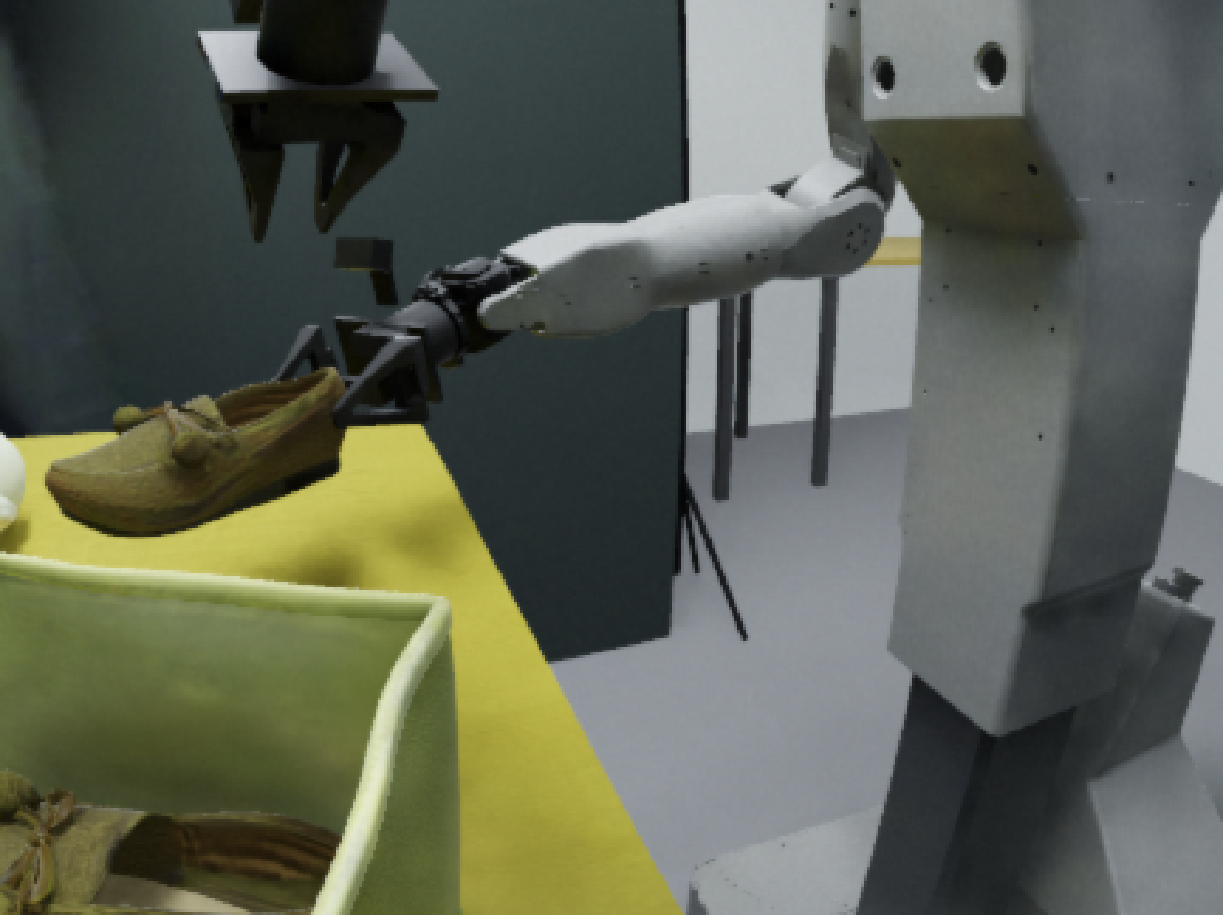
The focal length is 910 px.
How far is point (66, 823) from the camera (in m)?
0.30
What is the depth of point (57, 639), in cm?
33.2
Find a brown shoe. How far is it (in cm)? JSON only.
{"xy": [196, 456], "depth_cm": 54.3}
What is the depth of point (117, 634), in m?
0.33
